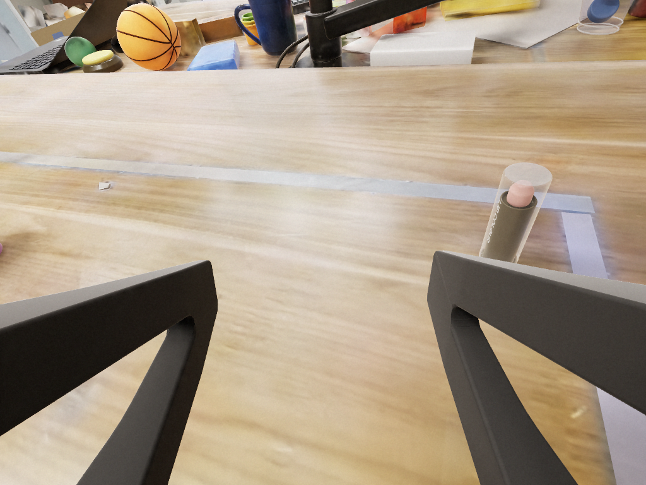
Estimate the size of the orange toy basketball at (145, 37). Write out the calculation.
True size: about 11.7 cm
Opposite edges: (122, 49), (175, 23)
Size in pixels = sqrt((175 - 122)^2 + (49 - 23)^2) = 59 px
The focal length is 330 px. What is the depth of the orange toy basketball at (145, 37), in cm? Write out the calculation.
Depth = focal length * true size / size in pixels = 330 * 11.7 / 59 = 65.4 cm
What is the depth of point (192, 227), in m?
0.277
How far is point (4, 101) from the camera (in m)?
0.587
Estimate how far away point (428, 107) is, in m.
0.356
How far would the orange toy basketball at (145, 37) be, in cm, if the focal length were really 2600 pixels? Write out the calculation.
Depth = focal length * true size / size in pixels = 2600 * 11.7 / 59 = 515.6 cm
